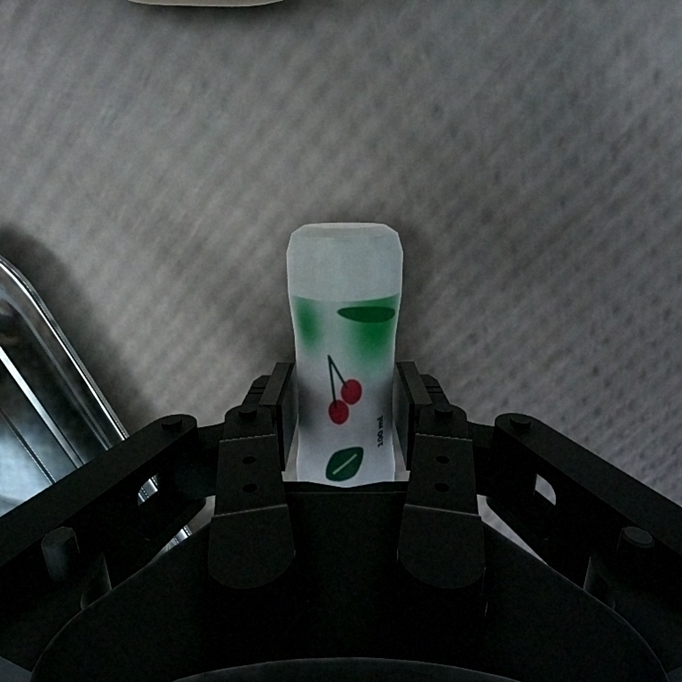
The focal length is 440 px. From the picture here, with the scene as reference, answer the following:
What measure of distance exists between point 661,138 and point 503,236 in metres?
0.061

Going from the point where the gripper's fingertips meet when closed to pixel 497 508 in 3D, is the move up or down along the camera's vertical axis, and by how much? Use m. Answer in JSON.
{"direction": "down", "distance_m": 0.025}

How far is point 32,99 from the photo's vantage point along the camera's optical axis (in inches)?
5.89

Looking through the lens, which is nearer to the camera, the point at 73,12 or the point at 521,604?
the point at 521,604

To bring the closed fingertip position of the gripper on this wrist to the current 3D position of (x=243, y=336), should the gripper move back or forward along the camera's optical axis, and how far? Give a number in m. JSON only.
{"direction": "forward", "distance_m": 0.019}

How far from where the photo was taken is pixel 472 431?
0.117 metres

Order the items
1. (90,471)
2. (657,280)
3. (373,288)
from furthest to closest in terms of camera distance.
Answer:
1. (657,280)
2. (373,288)
3. (90,471)

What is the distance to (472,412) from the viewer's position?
0.186 meters

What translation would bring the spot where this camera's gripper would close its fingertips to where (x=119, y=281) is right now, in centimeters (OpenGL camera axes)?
(-8.7, 4.1, -1.3)

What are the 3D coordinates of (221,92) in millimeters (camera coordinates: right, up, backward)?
(-41, 84, -149)

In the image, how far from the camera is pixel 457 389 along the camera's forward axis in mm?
182

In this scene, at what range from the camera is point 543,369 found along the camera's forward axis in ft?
0.589

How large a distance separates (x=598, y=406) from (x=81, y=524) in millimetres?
188

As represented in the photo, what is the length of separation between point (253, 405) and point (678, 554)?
9.3 cm

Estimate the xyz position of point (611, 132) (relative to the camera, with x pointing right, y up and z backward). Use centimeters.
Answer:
(9.4, 7.2, -15.2)

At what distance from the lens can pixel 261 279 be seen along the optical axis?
6.65 inches

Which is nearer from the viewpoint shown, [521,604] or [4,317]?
[521,604]

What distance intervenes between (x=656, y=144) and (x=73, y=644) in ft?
0.673

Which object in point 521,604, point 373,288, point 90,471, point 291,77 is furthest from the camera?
point 291,77

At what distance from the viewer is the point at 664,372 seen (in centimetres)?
18.0

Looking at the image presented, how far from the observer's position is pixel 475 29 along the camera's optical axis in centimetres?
14.3

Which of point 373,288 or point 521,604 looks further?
point 373,288

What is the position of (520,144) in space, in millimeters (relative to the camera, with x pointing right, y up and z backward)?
(63, 69, -153)

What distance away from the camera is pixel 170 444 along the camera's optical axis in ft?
0.336

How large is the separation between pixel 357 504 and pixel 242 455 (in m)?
0.025

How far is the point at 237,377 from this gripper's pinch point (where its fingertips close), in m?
0.051

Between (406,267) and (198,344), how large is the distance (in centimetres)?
8.8
